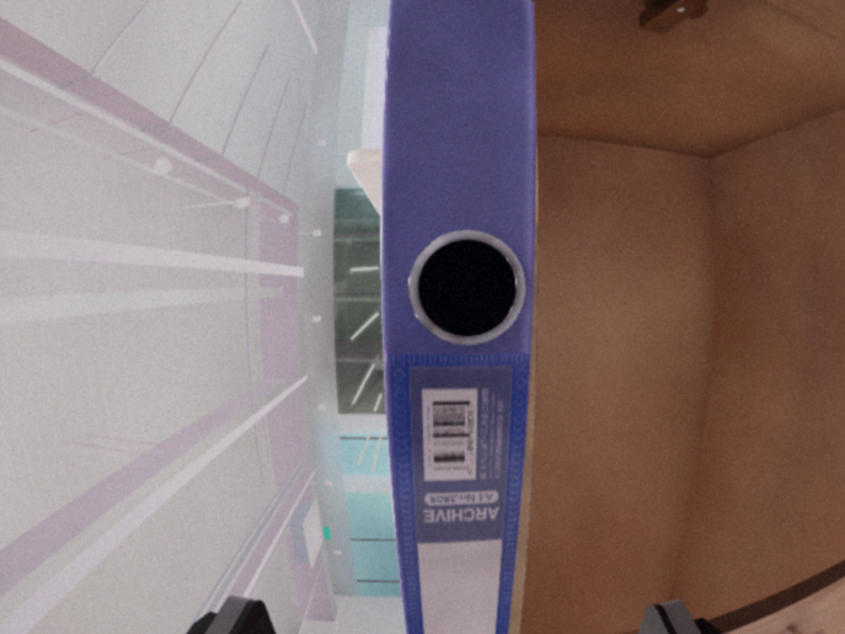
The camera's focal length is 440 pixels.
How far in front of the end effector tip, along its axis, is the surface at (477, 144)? 37 mm or so.
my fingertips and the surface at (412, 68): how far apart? The fingertips are 133 mm from the surface at (412, 68).
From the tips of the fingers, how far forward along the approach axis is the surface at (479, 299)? Something like 37 mm.
